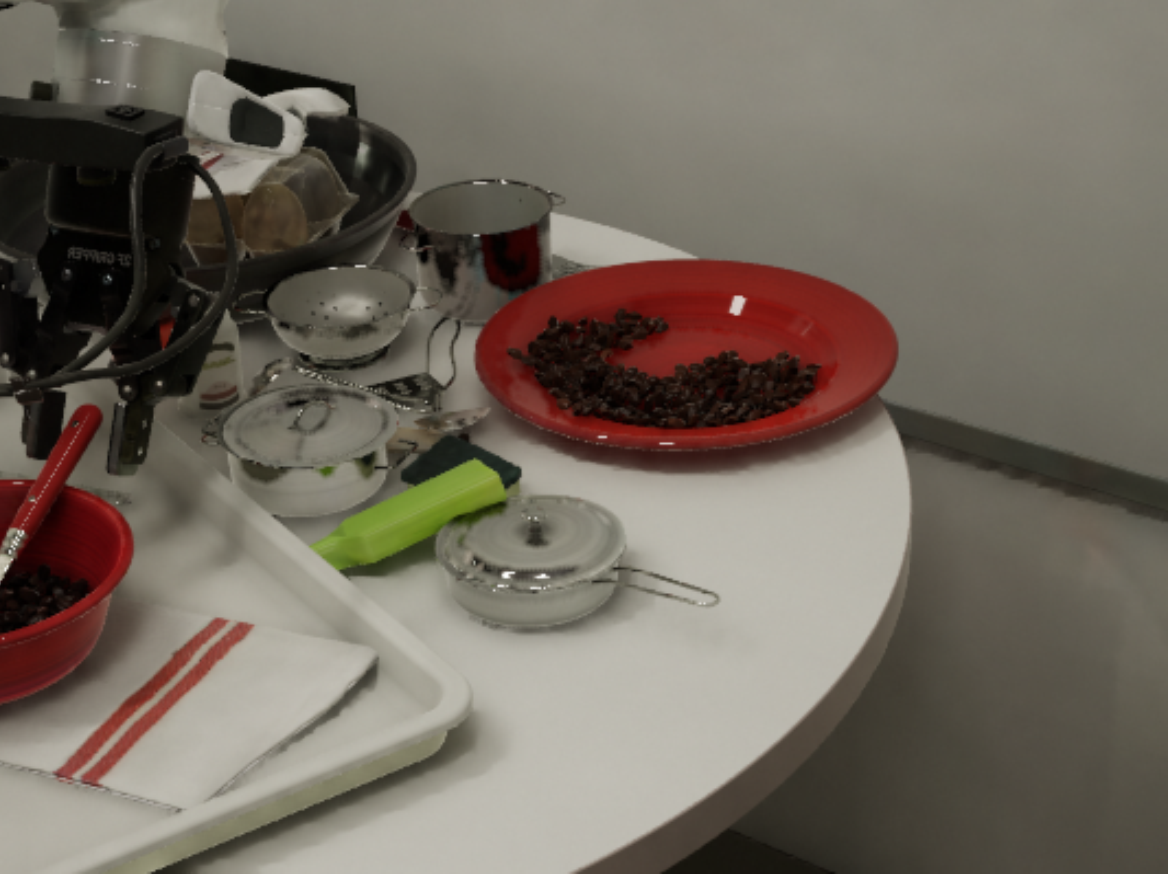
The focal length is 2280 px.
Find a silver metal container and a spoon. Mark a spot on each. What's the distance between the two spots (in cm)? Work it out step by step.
Silver metal container: pixel (459, 250), depth ≈ 146.8 cm
Spoon: pixel (71, 434), depth ≈ 120.0 cm
Offset across the image ≈ 23.2 cm
Depth offset = 146.8 − 120.0 = 26.8 cm
Distance = √(offset across the image² + depth offset²) = √(23.2² + 26.8²) = 35.4 cm
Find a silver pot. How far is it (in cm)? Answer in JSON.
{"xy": [356, 478], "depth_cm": 128.3}
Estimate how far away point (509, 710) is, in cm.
111.1
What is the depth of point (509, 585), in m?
1.157
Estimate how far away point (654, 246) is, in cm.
159.9
